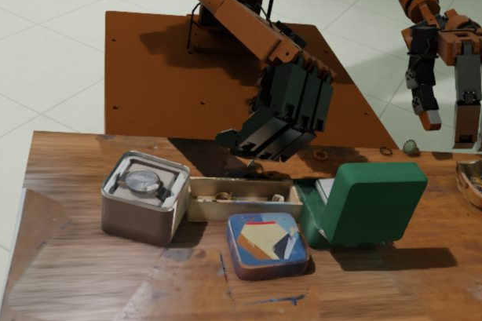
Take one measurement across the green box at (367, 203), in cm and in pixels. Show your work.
Physical size ≈ 15.2 cm
Opposite edges: (302, 208), (419, 200)
Apparent size = √((419 - 302)² + (208 - 200)²) = 117 px
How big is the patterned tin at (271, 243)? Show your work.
Physical size ≈ 9.4 cm
Opposite edges: (229, 249), (302, 239)
Apparent size = √((302 - 229)² + (249 - 239)²) = 74 px
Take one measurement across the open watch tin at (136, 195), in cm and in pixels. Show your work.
Physical size ≈ 11.3 cm
Opposite edges: (101, 186), (186, 208)
Apparent size = √((186 - 101)² + (208 - 186)²) = 88 px
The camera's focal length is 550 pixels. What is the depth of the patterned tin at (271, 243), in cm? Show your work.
Depth = focal length · physical size / apparent size = 550 · 9.4 / 74 = 69.9 cm
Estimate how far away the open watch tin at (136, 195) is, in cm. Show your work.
Depth = focal length · physical size / apparent size = 550 · 11.3 / 88 = 70.6 cm
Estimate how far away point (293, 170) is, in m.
0.846
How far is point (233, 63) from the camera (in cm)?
130.9
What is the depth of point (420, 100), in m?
0.893
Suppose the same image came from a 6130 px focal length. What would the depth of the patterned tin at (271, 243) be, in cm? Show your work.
Depth = focal length · physical size / apparent size = 6130 · 9.4 / 74 = 778.7 cm
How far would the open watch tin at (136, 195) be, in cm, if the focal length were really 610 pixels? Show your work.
Depth = focal length · physical size / apparent size = 610 · 11.3 / 88 = 78.3 cm
